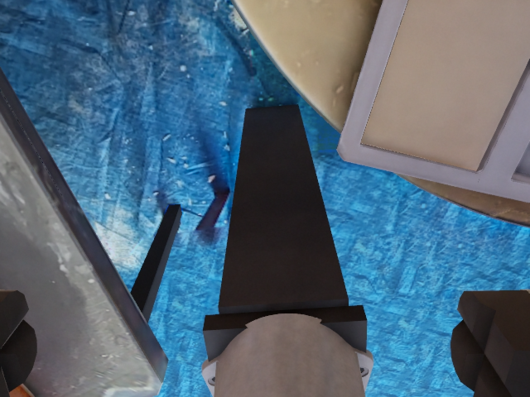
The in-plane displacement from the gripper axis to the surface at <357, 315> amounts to 0.100 m right and 0.244 m down.
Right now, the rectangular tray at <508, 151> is 0.353 m from the gripper tips.
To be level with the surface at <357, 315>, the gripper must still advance 0.305 m.
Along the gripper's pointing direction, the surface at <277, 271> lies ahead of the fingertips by 0.376 m.
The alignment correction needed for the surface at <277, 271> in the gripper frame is 0.019 m right and 0.237 m down.
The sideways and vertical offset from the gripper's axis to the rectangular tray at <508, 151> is 0.205 m right and 0.058 m down.
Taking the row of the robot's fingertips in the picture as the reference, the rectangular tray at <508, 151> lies above it.
